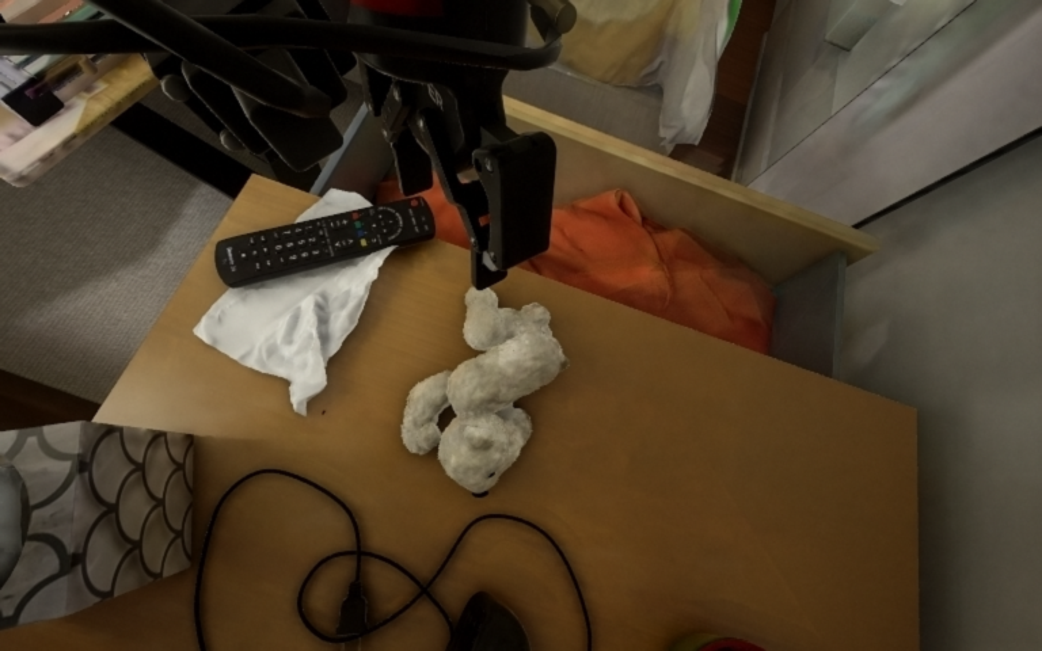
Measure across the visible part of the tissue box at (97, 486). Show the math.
True size ≈ 10.8 cm
Edges: (97, 423), (97, 603)
Apparent size = 603 - 423 = 180 px
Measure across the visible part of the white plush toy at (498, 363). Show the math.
True size ≈ 17.1 cm
Edges: (441, 463), (534, 302)
Apparent size = sqrt((534 - 441)^2 + (463 - 302)^2) = 186 px
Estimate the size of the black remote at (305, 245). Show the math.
True size ≈ 21.5 cm
Edges: (215, 267), (434, 215)
Apparent size = sqrt((434 - 215)^2 + (267 - 215)^2) = 225 px
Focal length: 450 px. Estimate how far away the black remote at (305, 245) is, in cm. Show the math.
Depth = focal length * true size / apparent size = 450 * 21.5 / 225 = 43.0 cm
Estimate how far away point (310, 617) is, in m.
0.369
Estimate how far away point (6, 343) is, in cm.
105.2
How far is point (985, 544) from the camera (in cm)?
48.1
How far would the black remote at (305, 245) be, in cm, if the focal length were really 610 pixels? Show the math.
Depth = focal length * true size / apparent size = 610 * 21.5 / 225 = 58.3 cm
